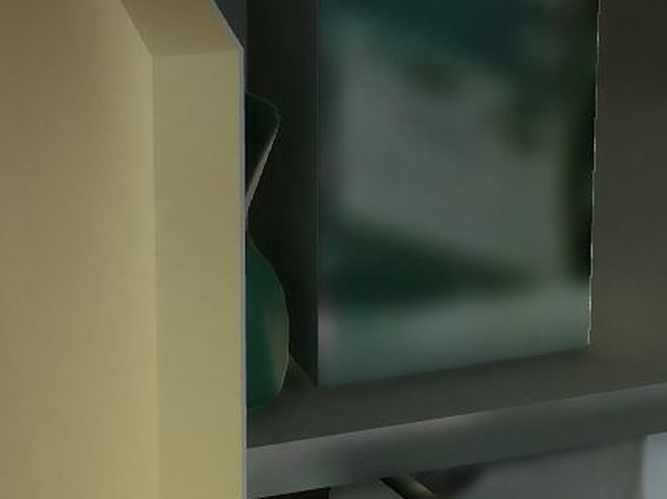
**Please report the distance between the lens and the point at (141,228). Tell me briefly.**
Somewhere near 87.8 centimeters.

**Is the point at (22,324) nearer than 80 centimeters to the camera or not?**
No.

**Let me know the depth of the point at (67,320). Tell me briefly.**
Approximately 98.1 centimeters.

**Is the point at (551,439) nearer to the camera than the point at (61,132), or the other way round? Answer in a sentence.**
That's the point at (61,132).

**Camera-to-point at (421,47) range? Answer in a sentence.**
It's roughly 139.0 centimeters from the lens.

